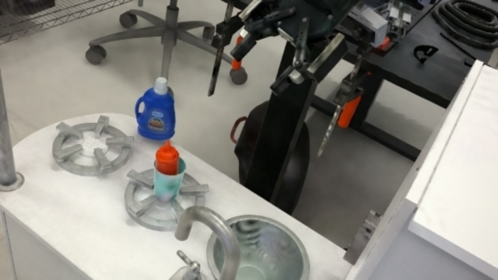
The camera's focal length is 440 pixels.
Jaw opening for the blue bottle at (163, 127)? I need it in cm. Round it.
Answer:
Width-wise, the blue bottle at (163, 127) comes in at 8 cm.
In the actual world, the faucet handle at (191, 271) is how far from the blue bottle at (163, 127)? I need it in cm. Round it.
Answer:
The real-world distance between the faucet handle at (191, 271) and the blue bottle at (163, 127) is approximately 32 cm.
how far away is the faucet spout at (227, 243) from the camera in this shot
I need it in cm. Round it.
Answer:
Measured from the camera, the faucet spout at (227, 243) is 52 cm away.
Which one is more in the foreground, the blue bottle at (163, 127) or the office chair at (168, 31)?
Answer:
Weighing the blue bottle at (163, 127) against the office chair at (168, 31) for camera distance, the nearer is the blue bottle.
